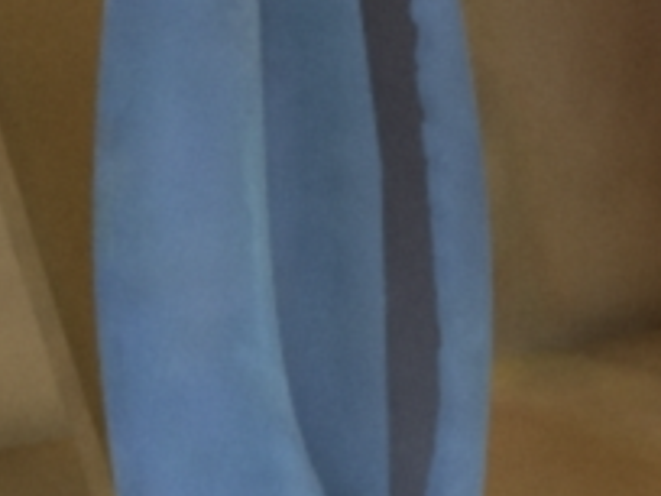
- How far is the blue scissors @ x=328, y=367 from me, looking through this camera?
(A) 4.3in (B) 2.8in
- A
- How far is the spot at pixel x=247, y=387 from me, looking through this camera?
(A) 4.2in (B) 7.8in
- A
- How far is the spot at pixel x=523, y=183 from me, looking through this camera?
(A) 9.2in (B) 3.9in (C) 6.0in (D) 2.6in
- A
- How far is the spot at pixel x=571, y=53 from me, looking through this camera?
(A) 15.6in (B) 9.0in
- B
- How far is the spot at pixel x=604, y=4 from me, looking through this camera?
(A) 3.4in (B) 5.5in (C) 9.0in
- C
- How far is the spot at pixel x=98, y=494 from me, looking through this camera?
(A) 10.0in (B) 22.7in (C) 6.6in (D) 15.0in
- C
